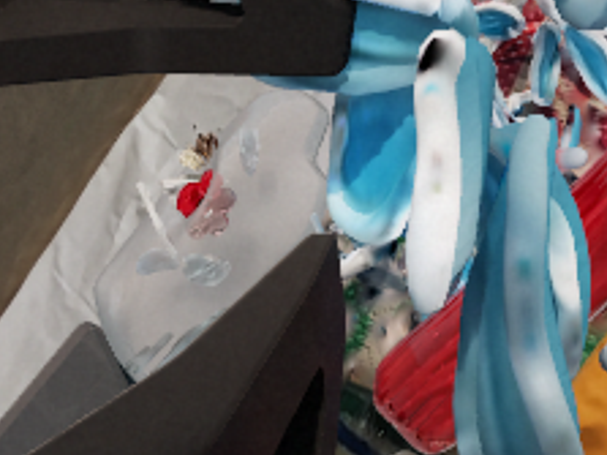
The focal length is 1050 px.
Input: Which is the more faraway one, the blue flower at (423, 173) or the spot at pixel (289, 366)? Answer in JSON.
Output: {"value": "blue flower at (423, 173)"}
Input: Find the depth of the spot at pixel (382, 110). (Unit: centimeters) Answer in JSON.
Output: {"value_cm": 17.4}
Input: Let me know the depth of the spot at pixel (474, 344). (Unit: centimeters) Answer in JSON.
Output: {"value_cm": 14.6}
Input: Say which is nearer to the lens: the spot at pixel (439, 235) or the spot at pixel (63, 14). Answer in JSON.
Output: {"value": "spot at pixel (439, 235)"}
